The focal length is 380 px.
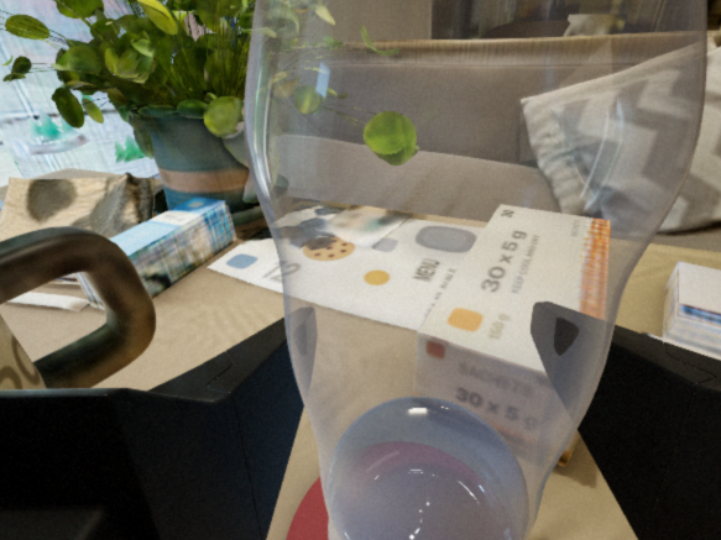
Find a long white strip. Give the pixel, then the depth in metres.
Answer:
[48,298], 0.297 metres

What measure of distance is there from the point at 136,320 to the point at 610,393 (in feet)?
0.56

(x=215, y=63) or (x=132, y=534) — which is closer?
(x=132, y=534)

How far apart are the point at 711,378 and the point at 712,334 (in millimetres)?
204

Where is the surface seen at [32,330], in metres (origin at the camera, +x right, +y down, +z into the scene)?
(-0.232, 0.043, 0.276)

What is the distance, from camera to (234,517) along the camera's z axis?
62 millimetres

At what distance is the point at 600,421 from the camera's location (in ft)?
0.26

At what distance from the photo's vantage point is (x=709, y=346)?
20.8cm

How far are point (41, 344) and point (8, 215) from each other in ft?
0.69

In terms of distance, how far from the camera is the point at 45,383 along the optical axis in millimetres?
145

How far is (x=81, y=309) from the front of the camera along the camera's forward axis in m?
0.29

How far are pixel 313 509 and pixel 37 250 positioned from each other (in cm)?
14.0

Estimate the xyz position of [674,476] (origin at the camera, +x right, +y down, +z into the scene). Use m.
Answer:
(0.053, 0.035, 0.062)

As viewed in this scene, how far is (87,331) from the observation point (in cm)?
27.1

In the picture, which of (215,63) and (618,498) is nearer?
(618,498)

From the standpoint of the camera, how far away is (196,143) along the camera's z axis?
361 millimetres

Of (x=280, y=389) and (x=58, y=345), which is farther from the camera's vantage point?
(x=58, y=345)

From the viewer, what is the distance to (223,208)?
0.35 meters
